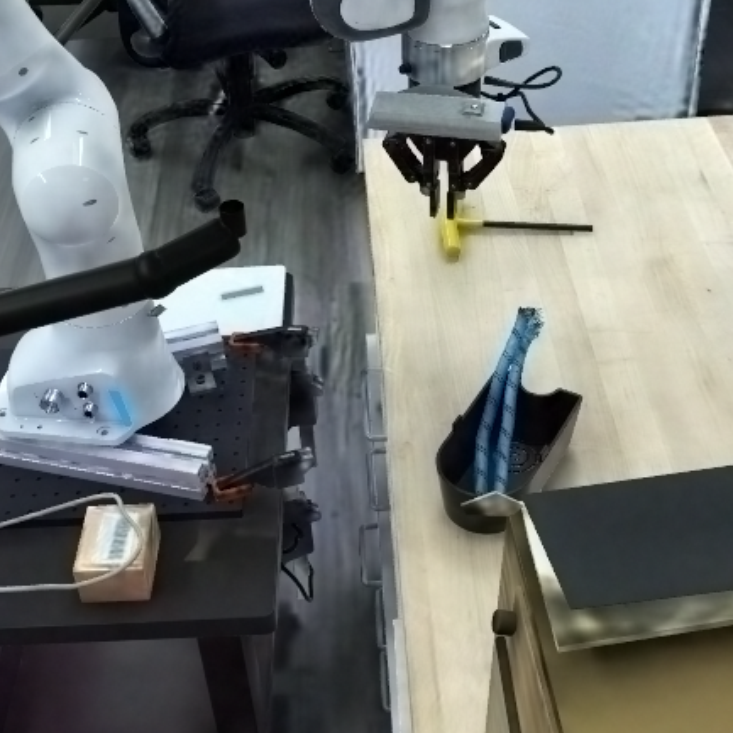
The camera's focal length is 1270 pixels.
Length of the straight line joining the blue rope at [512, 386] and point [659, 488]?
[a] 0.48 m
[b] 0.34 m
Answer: [a] 0.48 m
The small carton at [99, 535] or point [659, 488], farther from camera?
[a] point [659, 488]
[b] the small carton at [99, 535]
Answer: [b] the small carton at [99, 535]
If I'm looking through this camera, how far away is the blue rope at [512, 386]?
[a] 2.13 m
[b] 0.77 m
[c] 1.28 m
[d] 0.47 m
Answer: [c] 1.28 m
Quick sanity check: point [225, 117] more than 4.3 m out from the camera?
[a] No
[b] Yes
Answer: [a] No
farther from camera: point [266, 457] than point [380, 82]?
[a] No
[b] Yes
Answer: [a] No
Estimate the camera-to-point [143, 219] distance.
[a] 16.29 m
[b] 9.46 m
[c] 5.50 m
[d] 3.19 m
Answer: [d] 3.19 m
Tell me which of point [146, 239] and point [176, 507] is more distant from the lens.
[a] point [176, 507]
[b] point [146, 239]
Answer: [b] point [146, 239]
